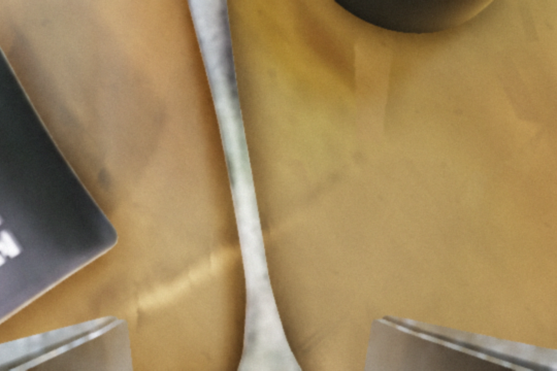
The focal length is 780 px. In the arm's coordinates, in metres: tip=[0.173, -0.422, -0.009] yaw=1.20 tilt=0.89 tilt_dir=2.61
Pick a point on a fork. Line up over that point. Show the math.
Fork: pixel (223, 82)
Where the gripper would land: (186, 353)
Error right in the image ≈ 0.006 m
Error up in the image ≈ 0.054 m
Image right, in the arm's axes = (cos(yaw), sin(yaw)) = (cos(1.20), sin(1.20)) = (0.362, 0.932)
Image up, in the arm's axes = (-sin(yaw), cos(yaw)) = (-0.932, 0.362)
Move = error right × image right + error up × image up = 0.006 × (0.362, 0.932) + 0.054 × (-0.932, 0.362) = (-0.048, 0.025) m
Target = tip + move = (0.173, -0.422) + (-0.048, 0.025) = (0.125, -0.397) m
Length of the move = √((-0.048)² + 0.025²) = 0.054 m
Lined up to begin with (within 0.02 m)? 0.054 ≥ 0.02, so no
